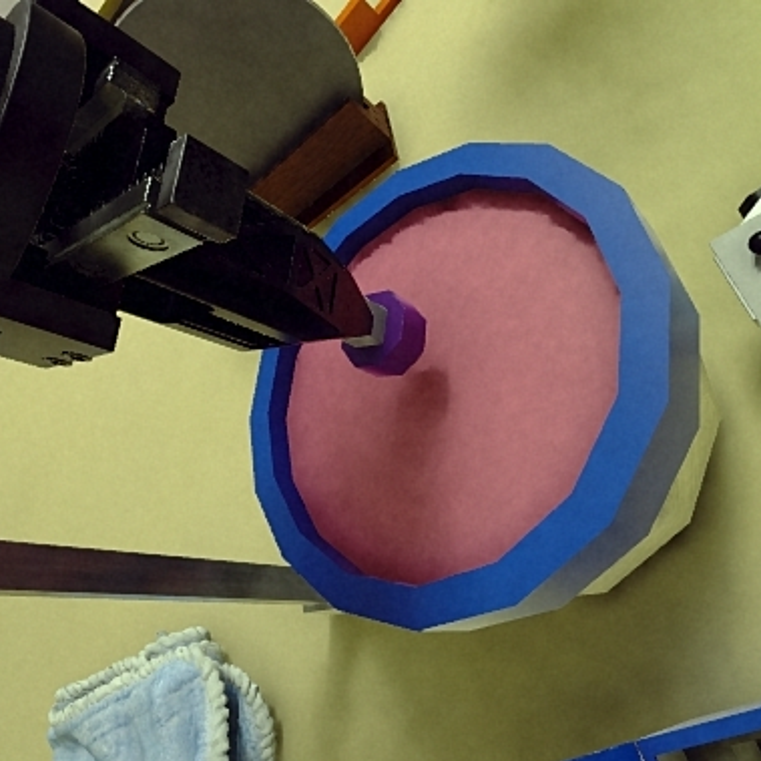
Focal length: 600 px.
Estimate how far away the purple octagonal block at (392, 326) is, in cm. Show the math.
Real span ≈ 2.5 cm
Edges: (369, 373), (405, 300)
Span in the image = √((405 - 369)² + (373 - 300)²) = 81 px
Depth = focal length × real span / span in the image = 600 × 2.5 / 81 = 18.5 cm
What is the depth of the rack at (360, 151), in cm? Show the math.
Real span ≈ 4.4 cm
Edges: (307, 136), (357, 192)
Span in the image = √((357 - 307)² + (192 - 136)²) = 75 px
Depth = focal length × real span / span in the image = 600 × 4.4 / 75 = 35.2 cm
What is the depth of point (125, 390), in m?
0.521
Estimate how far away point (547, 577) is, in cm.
14.8
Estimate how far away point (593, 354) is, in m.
0.166
